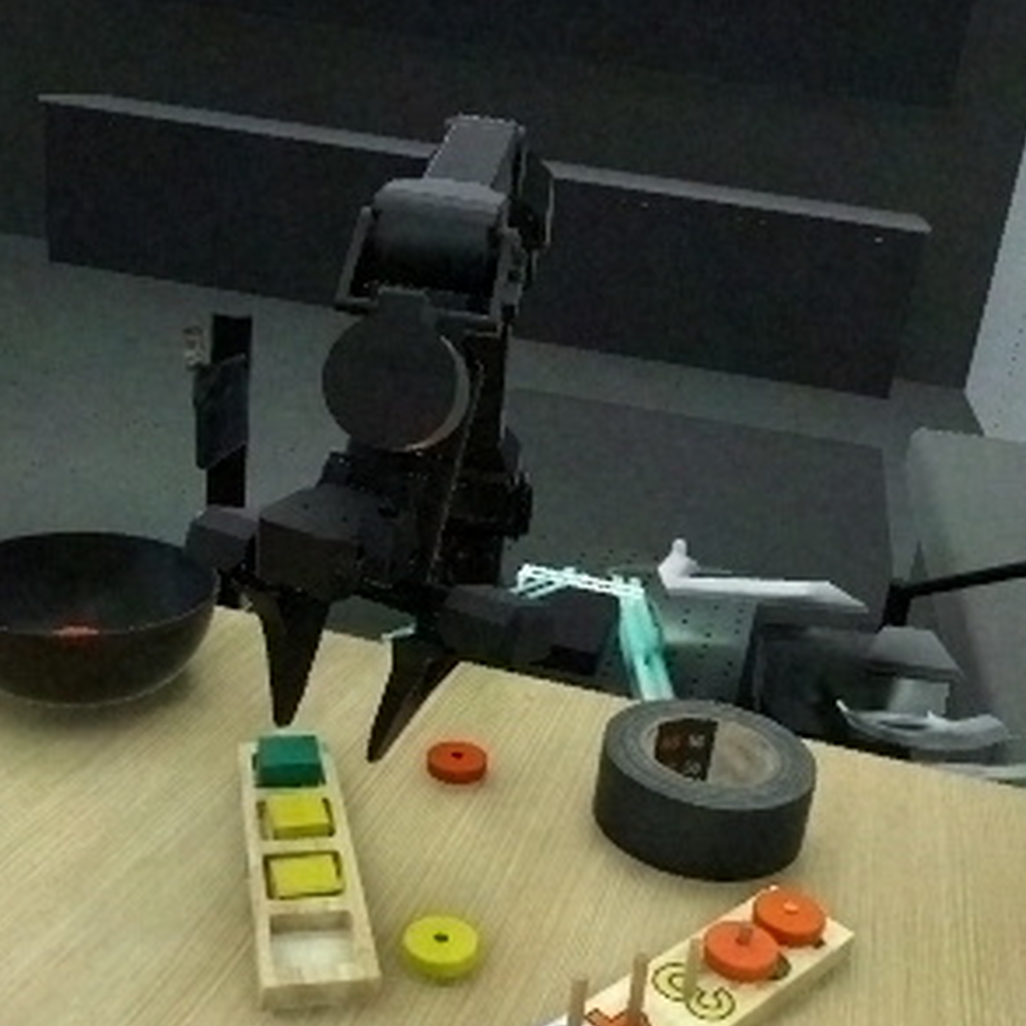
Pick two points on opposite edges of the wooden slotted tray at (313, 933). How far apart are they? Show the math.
Physical size ≈ 5.3 cm
Edge pixels: (249, 877), (356, 868)
Apparent size = √((356 - 249)² + (877 - 868)²) = 107 px
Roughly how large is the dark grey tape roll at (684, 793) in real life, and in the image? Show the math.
Physical size ≈ 11.9 cm
Edge pixels: (599, 769), (808, 811)
Apparent size = √((808 - 599)² + (811 - 769)²) = 213 px
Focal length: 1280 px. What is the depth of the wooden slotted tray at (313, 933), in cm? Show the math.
Distance = focal length · physical size / apparent size = 1280 · 5.3 / 107 = 63.4 cm
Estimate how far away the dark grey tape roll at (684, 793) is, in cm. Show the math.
Distance = focal length · physical size / apparent size = 1280 · 11.9 / 213 = 71.5 cm
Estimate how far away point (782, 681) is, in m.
1.059
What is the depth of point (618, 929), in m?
0.660
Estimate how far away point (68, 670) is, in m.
0.754
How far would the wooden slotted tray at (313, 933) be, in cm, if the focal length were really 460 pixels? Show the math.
Distance = focal length · physical size / apparent size = 460 · 5.3 / 107 = 22.8 cm
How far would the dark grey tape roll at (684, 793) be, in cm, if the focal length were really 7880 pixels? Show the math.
Distance = focal length · physical size / apparent size = 7880 · 11.9 / 213 = 440.2 cm
